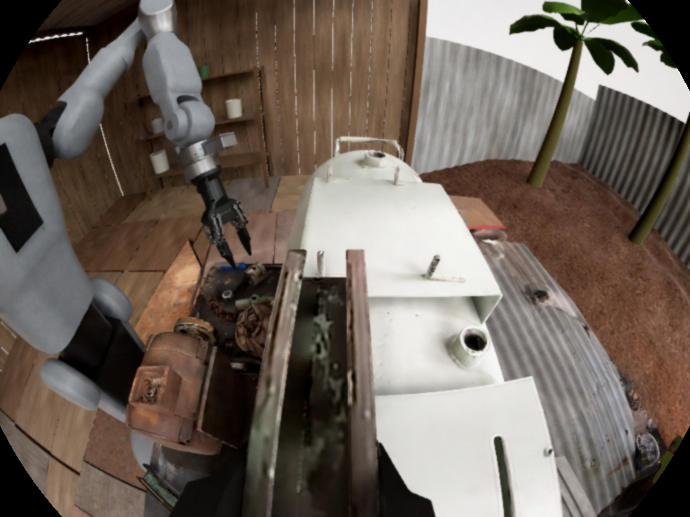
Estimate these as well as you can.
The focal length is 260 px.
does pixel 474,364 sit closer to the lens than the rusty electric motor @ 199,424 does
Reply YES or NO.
YES
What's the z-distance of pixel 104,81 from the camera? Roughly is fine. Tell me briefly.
I'd say 0.28m.
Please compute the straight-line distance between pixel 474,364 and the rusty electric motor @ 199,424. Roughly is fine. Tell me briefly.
Best guess: 0.35m.
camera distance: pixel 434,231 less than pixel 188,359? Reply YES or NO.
YES
